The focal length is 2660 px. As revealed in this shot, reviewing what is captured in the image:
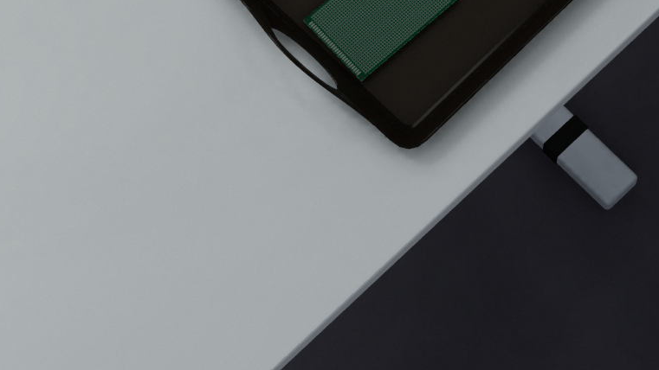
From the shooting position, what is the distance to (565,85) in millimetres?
2430

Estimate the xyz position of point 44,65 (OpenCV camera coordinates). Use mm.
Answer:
(-263, -111, 2450)

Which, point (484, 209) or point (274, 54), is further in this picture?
point (484, 209)

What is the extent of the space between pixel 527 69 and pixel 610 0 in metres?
0.10

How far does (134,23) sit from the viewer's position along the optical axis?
2.46 meters

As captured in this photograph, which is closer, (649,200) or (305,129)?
(305,129)

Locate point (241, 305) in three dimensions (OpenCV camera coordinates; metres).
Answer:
(-0.079, 0.108, 2.378)

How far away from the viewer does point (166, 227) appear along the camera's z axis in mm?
2401

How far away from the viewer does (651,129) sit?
10.881 ft

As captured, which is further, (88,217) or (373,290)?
(373,290)

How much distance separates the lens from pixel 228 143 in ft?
7.95

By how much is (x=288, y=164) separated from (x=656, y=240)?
969 millimetres

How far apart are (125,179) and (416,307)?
906 millimetres

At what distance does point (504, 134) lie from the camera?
2.42 meters

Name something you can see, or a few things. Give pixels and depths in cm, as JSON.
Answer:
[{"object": "black tray", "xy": [411, 102], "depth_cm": 242.5}, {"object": "green circuit board", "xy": [371, 25], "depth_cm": 244.3}]

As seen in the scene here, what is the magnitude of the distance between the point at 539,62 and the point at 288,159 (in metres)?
0.25

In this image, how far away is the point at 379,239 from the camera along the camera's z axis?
239.2cm

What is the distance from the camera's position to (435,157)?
2.41 metres
